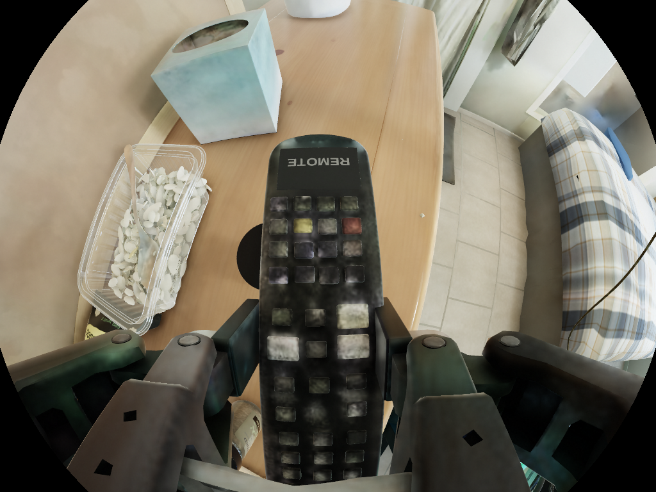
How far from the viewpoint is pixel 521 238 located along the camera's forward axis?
3.769 feet

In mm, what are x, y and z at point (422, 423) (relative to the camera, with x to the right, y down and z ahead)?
(11, 21, 21)

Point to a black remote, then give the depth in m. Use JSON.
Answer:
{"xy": [339, 234], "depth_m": 0.085}

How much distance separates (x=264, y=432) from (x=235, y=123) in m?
0.29

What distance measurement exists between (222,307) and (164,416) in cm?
22.2

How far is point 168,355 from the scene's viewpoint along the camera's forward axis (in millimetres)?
38

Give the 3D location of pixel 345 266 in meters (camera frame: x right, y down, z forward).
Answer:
(0.006, 0.007, 0.082)

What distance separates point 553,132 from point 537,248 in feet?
2.48

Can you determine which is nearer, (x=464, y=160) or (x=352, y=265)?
(x=352, y=265)

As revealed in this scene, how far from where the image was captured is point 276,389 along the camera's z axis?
0.07m

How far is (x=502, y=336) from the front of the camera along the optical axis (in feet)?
0.14

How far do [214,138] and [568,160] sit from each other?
162.4 centimetres

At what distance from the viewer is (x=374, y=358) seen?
7.2 centimetres

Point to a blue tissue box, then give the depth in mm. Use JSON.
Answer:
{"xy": [202, 79], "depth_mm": 169}

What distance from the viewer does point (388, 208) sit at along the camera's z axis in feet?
0.79

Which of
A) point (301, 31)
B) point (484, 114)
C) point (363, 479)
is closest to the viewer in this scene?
point (363, 479)

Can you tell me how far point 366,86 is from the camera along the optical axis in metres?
0.29

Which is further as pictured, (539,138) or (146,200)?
(539,138)

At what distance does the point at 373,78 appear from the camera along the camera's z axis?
0.30 meters
